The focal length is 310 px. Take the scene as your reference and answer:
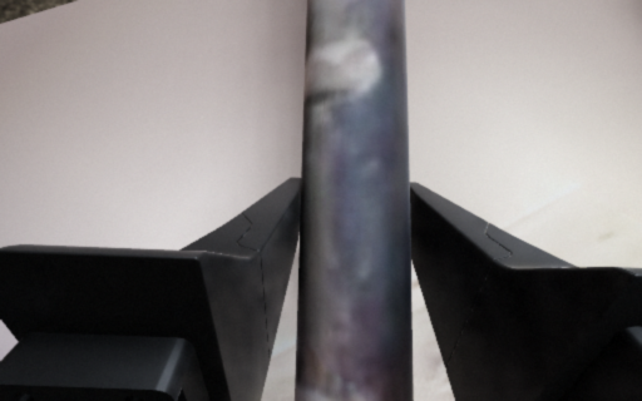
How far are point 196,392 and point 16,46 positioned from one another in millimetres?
218

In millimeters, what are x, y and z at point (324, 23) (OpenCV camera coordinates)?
(1, -57, 100)

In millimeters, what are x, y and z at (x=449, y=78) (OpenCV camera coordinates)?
(69, -66, 167)

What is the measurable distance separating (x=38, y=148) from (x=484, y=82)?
0.233 metres

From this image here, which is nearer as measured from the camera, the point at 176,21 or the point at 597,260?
the point at 597,260

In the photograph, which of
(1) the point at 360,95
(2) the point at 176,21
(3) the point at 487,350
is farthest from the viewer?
(2) the point at 176,21

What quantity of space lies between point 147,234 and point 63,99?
86 mm

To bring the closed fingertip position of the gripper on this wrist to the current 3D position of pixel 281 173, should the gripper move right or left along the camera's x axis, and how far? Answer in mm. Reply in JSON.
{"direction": "left", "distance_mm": 29}

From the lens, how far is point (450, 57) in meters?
0.170

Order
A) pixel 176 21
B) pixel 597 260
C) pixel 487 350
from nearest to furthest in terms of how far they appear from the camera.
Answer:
1. pixel 487 350
2. pixel 597 260
3. pixel 176 21

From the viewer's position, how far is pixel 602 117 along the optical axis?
0.540 ft

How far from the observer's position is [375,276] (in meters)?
0.080

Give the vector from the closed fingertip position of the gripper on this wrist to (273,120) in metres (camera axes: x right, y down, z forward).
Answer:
(-0.034, -0.039, 0.049)

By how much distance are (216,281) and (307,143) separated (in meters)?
0.063

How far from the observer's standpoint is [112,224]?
147 millimetres

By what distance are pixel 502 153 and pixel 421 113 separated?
0.046m

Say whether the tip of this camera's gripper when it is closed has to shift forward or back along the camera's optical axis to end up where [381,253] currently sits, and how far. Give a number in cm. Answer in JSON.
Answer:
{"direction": "back", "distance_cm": 2.9}

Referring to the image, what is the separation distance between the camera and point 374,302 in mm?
79

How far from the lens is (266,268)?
0.066m

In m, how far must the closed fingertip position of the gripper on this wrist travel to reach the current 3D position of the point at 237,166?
0.069

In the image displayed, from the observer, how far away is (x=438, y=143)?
160 mm

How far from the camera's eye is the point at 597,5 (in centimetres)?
17.9

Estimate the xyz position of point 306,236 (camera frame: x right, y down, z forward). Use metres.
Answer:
(-0.004, 0.010, 0.090)

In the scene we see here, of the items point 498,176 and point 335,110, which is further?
point 498,176

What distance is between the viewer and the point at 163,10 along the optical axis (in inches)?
6.80
